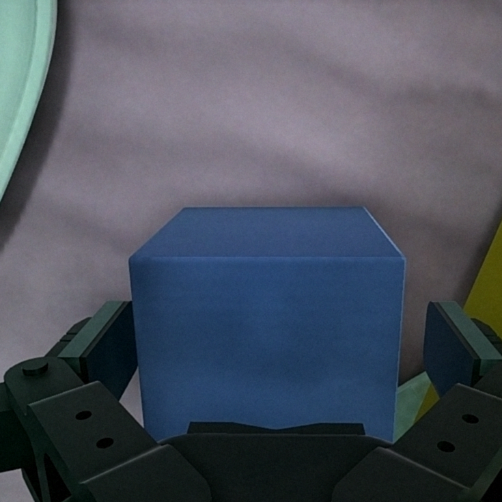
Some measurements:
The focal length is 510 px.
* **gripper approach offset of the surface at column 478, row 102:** 3.6 centimeters.
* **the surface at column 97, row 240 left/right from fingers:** 7.0 centimeters left.
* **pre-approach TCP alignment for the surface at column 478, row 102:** 6.5 centimeters right, 6.4 centimeters up.
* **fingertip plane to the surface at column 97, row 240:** 4.2 centimeters.
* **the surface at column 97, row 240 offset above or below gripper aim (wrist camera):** 1.4 centimeters up.
